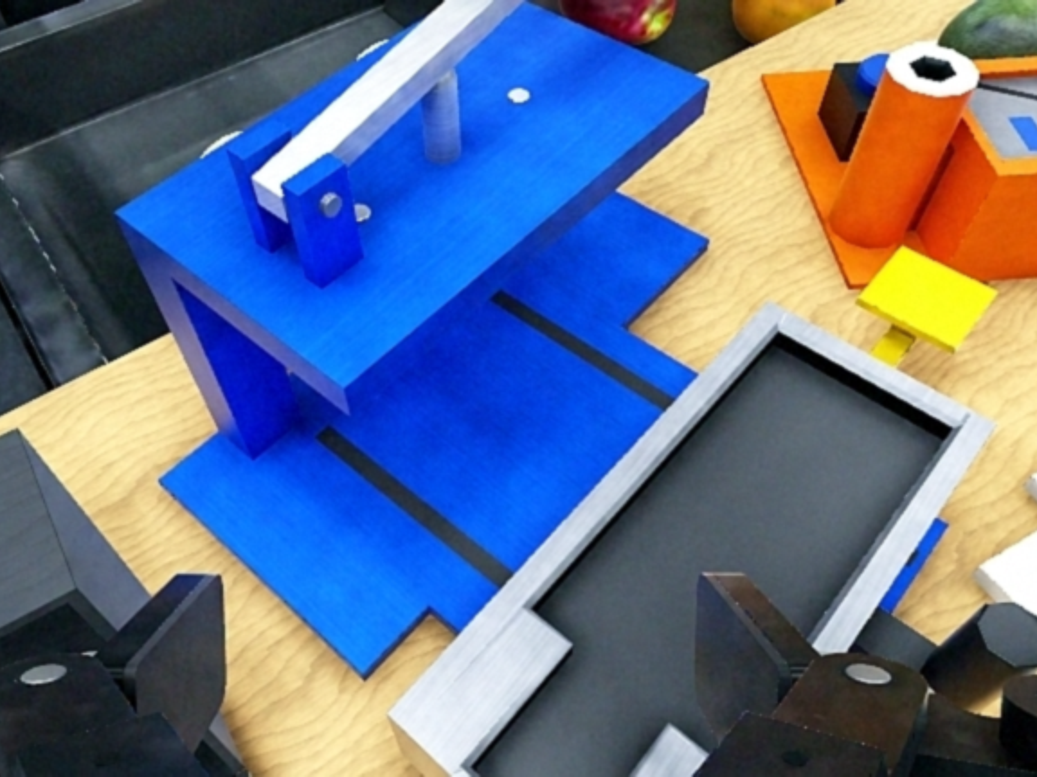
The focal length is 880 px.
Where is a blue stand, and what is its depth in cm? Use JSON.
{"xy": [386, 292], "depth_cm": 23.6}
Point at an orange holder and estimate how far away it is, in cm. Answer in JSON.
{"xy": [875, 153], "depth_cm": 37.0}
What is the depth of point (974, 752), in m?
0.091
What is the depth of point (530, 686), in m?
0.246
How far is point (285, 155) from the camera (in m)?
0.225
